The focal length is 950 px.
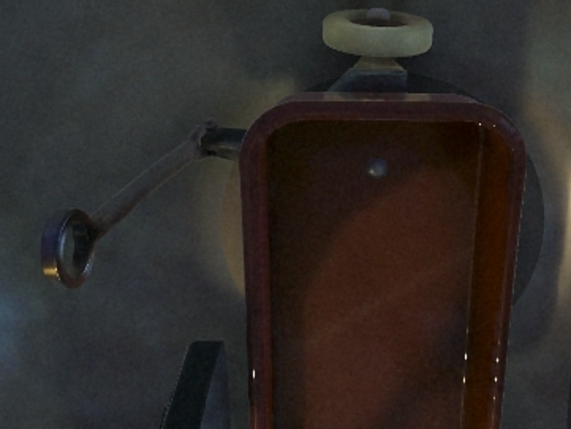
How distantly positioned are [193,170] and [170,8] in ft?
0.134

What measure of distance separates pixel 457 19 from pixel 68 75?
3.04 inches

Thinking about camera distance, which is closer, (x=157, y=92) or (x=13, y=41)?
(x=13, y=41)

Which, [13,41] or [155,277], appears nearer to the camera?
[13,41]

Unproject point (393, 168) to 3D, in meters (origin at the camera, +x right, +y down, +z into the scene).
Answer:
(0.020, -0.009, 0.181)

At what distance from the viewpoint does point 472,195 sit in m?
0.182

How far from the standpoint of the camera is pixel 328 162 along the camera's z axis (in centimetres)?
18.1

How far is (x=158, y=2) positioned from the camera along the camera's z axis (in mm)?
181

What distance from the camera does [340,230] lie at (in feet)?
0.610

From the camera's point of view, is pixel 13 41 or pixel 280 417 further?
pixel 280 417

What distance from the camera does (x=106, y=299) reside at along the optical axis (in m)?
0.212

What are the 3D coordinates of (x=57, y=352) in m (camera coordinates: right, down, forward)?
(-0.049, 0.030, 0.207)

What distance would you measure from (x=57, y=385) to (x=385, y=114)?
97 mm

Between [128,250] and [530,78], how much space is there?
0.310ft

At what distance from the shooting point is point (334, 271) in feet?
0.622

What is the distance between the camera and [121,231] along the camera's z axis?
21.0 cm

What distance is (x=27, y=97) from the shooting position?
7.07 inches

